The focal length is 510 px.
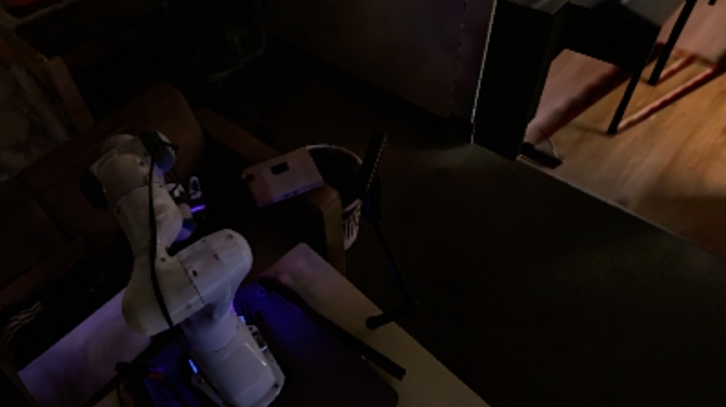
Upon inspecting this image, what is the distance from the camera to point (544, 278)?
89.67 inches

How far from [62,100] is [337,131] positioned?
147.6cm

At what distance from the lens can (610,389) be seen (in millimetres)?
2008

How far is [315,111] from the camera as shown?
2.948 meters

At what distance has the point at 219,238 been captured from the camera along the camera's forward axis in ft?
3.102

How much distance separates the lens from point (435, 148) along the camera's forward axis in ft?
9.038

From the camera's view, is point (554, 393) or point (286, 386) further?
point (554, 393)

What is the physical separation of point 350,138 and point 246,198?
4.054 feet

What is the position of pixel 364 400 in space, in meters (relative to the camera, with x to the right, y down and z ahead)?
(-0.010, 0.416, 1.171)

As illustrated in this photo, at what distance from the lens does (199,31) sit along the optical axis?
214.3cm

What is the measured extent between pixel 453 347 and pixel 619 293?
70.7 cm

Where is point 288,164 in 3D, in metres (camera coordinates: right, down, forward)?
(-0.260, -0.137, 1.682)

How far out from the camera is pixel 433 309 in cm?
218.1

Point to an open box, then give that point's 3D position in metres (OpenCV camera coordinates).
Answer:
[95,337], at (-0.741, 0.361, 1.365)

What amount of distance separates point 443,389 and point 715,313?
1.510 metres

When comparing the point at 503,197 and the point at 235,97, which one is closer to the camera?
the point at 503,197

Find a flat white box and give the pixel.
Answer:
(293, 180)

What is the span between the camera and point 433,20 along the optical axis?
96.06 inches
